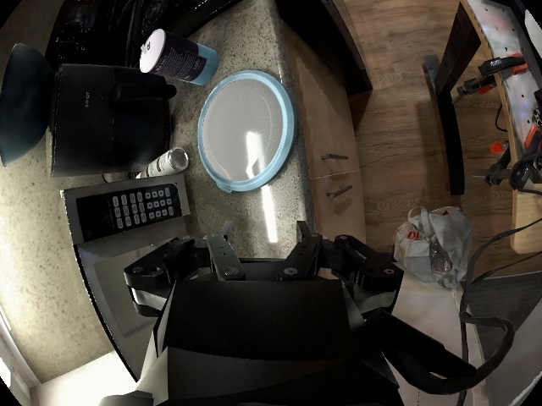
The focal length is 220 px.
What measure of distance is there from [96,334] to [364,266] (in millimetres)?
812

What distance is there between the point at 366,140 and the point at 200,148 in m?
0.910

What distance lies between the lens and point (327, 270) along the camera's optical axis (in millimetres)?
508

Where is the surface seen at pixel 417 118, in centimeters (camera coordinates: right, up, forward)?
(72.5, 41.6, 87.3)

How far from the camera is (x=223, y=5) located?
323 millimetres

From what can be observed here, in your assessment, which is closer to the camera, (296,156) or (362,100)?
(296,156)

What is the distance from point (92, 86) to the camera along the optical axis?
12.08 inches

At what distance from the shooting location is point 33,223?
357 millimetres

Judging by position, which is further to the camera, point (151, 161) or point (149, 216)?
point (151, 161)

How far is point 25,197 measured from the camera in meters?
0.339

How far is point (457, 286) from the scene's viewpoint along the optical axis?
1.926ft

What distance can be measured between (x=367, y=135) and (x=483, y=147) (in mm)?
643

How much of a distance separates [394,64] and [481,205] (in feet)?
2.784

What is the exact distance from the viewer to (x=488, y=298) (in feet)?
2.422

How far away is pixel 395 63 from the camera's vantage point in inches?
33.91

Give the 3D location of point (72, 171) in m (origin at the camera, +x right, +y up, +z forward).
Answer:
(-0.442, 0.071, 0.350)

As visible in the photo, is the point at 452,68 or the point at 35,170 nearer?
the point at 35,170
